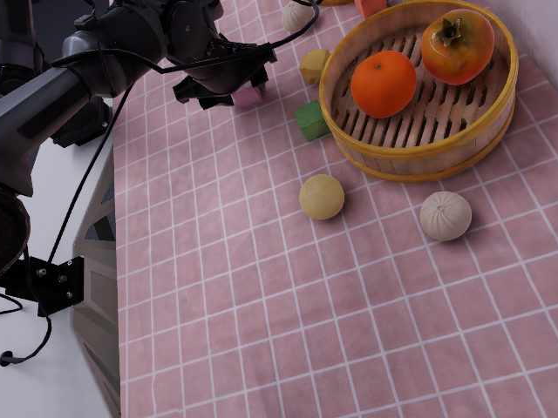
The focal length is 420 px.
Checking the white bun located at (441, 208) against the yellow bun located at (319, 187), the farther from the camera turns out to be the yellow bun.
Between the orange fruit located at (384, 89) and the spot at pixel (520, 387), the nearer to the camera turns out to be the spot at pixel (520, 387).
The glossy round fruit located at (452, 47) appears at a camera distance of 43.1 centimetres.
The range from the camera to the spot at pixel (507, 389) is 36.9 centimetres.
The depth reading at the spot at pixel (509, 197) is 43.6 centimetres.
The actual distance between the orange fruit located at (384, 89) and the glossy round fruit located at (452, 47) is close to 8.0 centimetres.
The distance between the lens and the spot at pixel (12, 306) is 67.1 centimetres.
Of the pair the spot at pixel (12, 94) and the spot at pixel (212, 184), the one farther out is the spot at pixel (212, 184).
